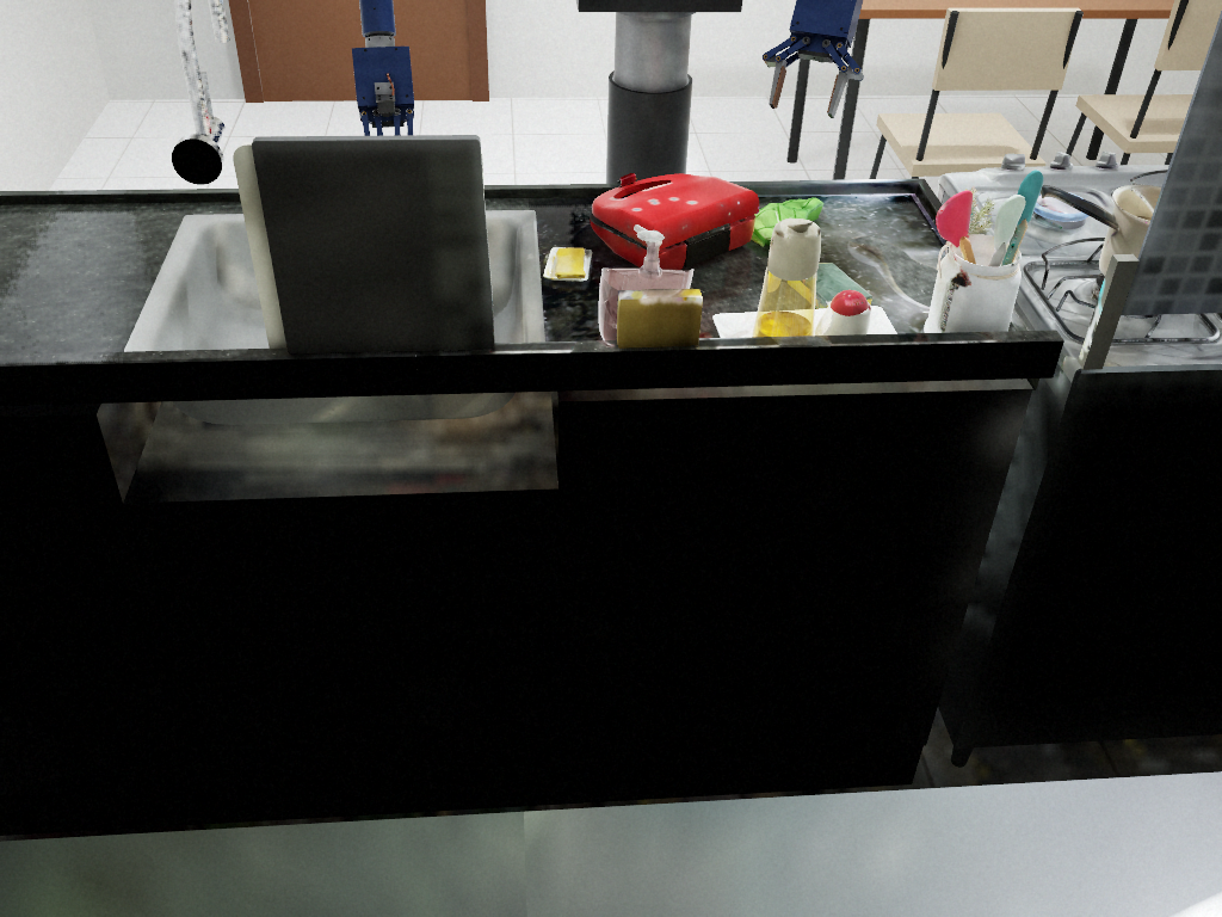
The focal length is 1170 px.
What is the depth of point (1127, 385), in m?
1.611
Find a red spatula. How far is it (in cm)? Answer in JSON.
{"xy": [960, 221], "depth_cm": 153.4}
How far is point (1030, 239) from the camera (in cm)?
187.4
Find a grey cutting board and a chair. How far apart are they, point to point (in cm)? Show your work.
Grey cutting board: at (368, 285), depth ≈ 141.5 cm
Chair: at (1014, 59), depth ≈ 298.6 cm
Gap in the image plane ≈ 155.5 cm
Depth gap = 298.6 - 141.5 = 157.1 cm
Total distance = √(gap in the image plane² + depth gap²) = √(155.5² + 157.1²) = 221.0 cm
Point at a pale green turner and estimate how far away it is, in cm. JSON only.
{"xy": [1005, 216], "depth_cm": 148.7}
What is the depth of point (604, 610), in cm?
178.6
